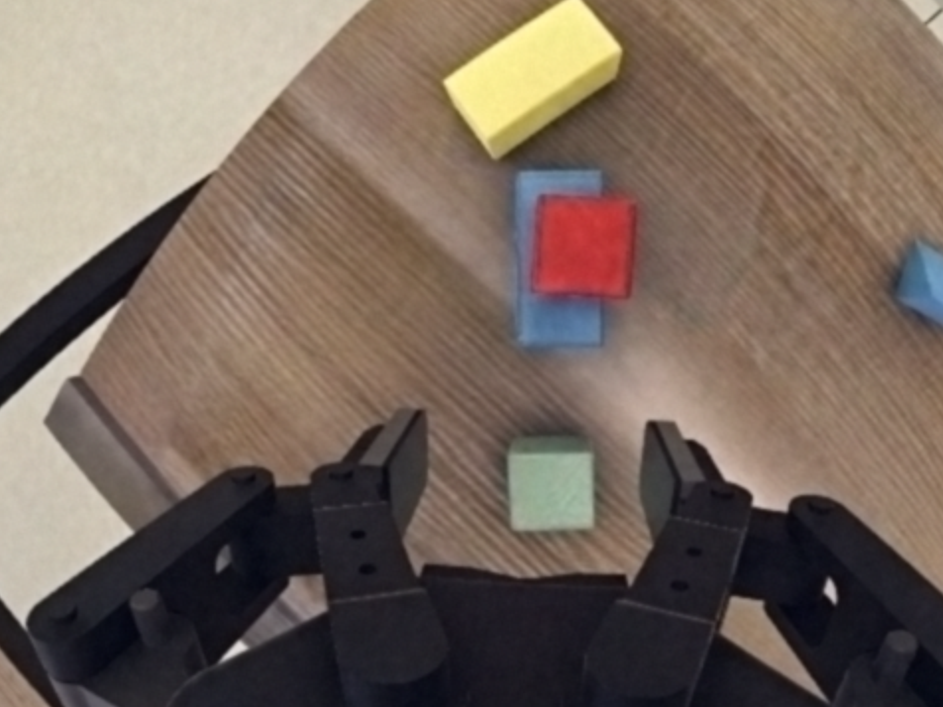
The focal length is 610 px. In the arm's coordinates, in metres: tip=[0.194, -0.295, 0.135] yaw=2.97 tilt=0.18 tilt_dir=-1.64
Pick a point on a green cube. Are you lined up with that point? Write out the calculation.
Green cube: pixel (545, 490)
Going straight down, the gripper lands at: (543, 401)
Error right in the picture ≈ 0.003 m
Error up in the picture ≈ -0.027 m
Picture right, in the arm's axes = (cos(yaw), sin(yaw)) = (cos(2.97), sin(2.97)) = (-0.985, 0.171)
Picture up, in the arm's axes = (-sin(yaw), cos(yaw)) = (-0.171, -0.985)
Move = error right × picture right + error up × picture up = 0.003 × (-0.985, 0.171) + (-0.027) × (-0.171, -0.985) = (0.002, 0.027) m
Target = tip + move = (0.194, -0.295) + (0.002, 0.027) = (0.196, -0.268) m
Distance to move = √(0.002² + 0.027²) = 0.027 m
Lined up (within 0.02 m)? 0.027 ≥ 0.02, so no
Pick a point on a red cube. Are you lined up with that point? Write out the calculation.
Red cube: pixel (597, 248)
Going straight down, the gripper lands at: (543, 401)
Error right in the picture ≈ 0.015 m
Error up in the picture ≈ 0.054 m
Picture right, in the arm's axes = (cos(yaw), sin(yaw)) = (cos(2.97), sin(2.97)) = (-0.985, 0.171)
Picture up, in the arm's axes = (-sin(yaw), cos(yaw)) = (-0.171, -0.985)
Move = error right × picture right + error up × picture up = 0.015 × (-0.985, 0.171) + 0.054 × (-0.171, -0.985) = (-0.024, -0.051) m
Target = tip + move = (0.194, -0.295) + (-0.024, -0.051) = (0.170, -0.346) m
Distance to move = √((-0.024)² + (-0.051)²) = 0.056 m
Lined up (within 0.02 m)? 0.056 ≥ 0.02, so no
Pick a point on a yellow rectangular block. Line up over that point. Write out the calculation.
Yellow rectangular block: pixel (535, 54)
Going straight down, the gripper lands at: (543, 401)
Error right in the picture ≈ -0.008 m
Error up in the picture ≈ 0.127 m
Picture right, in the arm's axes = (cos(yaw), sin(yaw)) = (cos(2.97), sin(2.97)) = (-0.985, 0.171)
Picture up, in the arm's axes = (-sin(yaw), cos(yaw)) = (-0.171, -0.985)
Move = error right × picture right + error up × picture up = -0.008 × (-0.985, 0.171) + 0.127 × (-0.171, -0.985) = (-0.014, -0.126) m
Target = tip + move = (0.194, -0.295) + (-0.014, -0.126) = (0.180, -0.421) m
Distance to move = √((-0.014)² + (-0.126)²) = 0.127 m
Lined up before moving (within 0.02 m)? 0.127 ≥ 0.02, so no
